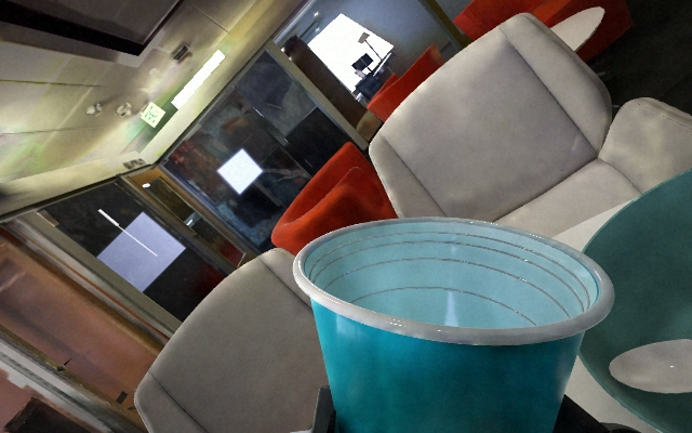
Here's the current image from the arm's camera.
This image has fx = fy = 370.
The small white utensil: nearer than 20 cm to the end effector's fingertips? yes
